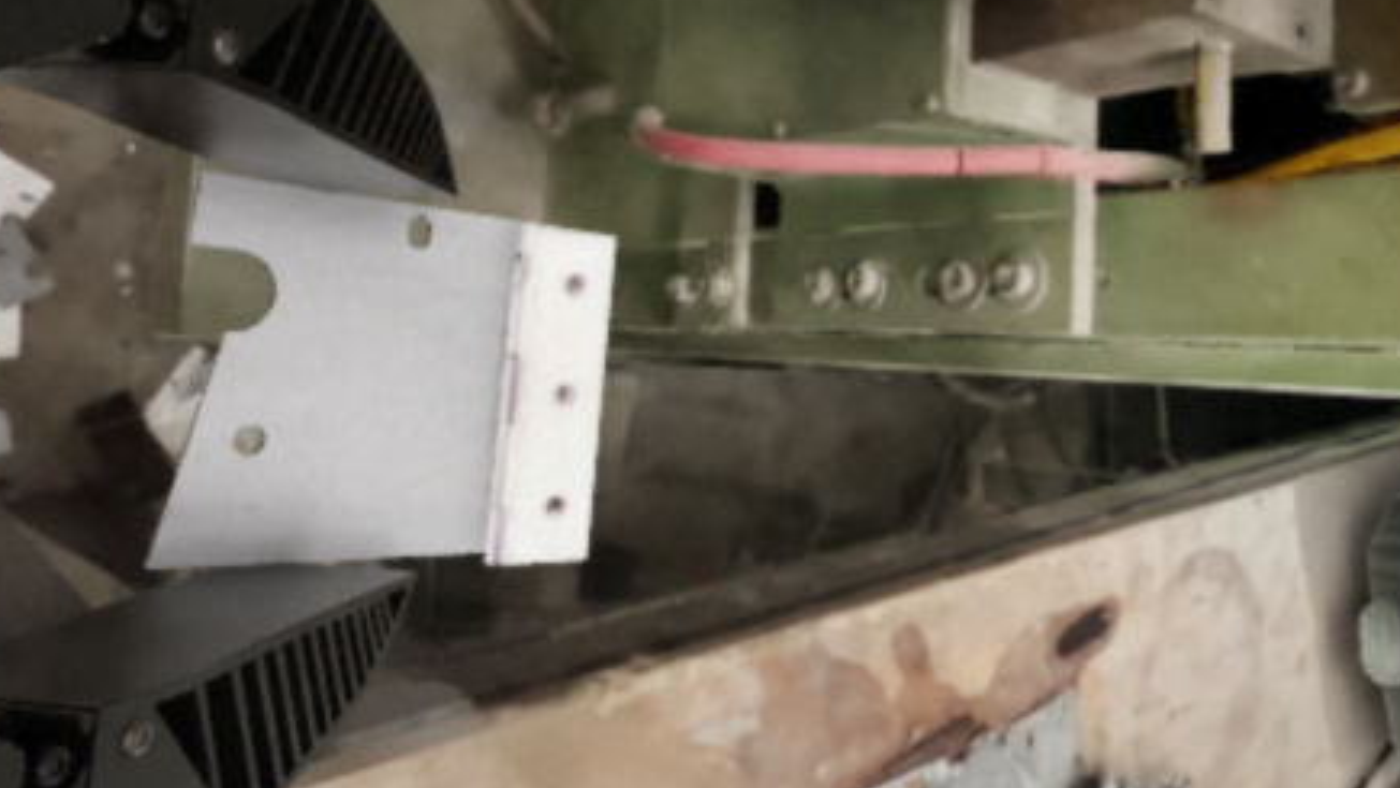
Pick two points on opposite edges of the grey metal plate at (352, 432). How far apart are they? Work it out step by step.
Actual size ≈ 5.7 cm
Endpoints: (314, 562), (365, 196)
Size in pixels = √((365 - 314)² + (562 - 196)²) = 370 px
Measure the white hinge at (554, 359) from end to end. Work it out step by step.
Actual size ≈ 5.8 cm
Endpoints: (535, 562), (568, 228)
Size in pixels = √((568 - 535)² + (562 - 228)²) = 336 px
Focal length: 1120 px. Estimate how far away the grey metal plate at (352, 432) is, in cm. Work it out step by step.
Distance from the camera = focal length × actual size / size in pixels = 1120 × 5.7 / 370 = 17.3 cm
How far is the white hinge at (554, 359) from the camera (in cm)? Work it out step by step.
Distance from the camera = focal length × actual size / size in pixels = 1120 × 5.8 / 336 = 19.3 cm
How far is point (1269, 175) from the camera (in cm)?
53.9
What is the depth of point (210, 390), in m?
0.163
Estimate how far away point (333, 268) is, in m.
0.175
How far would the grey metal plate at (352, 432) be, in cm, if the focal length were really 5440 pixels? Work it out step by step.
Distance from the camera = focal length × actual size / size in pixels = 5440 × 5.7 / 370 = 83.8 cm
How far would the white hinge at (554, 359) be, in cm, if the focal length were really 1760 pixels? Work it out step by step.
Distance from the camera = focal length × actual size / size in pixels = 1760 × 5.8 / 336 = 30.4 cm
